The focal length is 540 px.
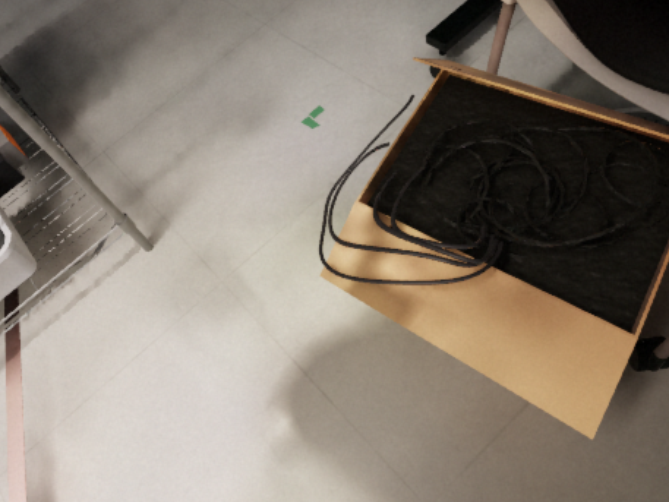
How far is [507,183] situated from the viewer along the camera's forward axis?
804 millimetres

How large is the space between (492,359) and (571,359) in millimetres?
88

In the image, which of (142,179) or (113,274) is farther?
(142,179)

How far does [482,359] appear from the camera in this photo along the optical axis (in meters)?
0.691

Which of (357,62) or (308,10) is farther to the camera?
(308,10)

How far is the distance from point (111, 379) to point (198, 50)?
1008 mm

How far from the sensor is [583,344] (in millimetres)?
657

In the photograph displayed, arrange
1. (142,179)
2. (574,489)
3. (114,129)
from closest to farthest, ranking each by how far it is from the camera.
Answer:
(574,489), (142,179), (114,129)

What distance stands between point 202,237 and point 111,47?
88.7 centimetres

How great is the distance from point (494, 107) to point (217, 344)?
687 millimetres

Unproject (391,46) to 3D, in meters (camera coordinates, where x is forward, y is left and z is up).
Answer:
(1.436, -0.148, 0.538)

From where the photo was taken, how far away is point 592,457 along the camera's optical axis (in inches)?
34.47

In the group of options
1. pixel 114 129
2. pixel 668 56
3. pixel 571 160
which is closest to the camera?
pixel 668 56

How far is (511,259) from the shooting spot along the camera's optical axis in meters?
0.743

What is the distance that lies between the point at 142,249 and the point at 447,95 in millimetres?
781

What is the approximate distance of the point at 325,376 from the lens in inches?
40.33

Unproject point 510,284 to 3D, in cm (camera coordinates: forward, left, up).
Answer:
(70.6, -22.2, -4.3)

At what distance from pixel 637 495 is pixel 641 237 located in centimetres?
40.3

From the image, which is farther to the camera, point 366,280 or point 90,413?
point 90,413

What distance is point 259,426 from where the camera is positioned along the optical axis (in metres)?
1.001

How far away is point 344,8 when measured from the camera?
5.104 ft

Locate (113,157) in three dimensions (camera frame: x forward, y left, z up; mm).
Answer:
(1454, 609, 258)

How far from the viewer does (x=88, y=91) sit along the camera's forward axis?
1626mm
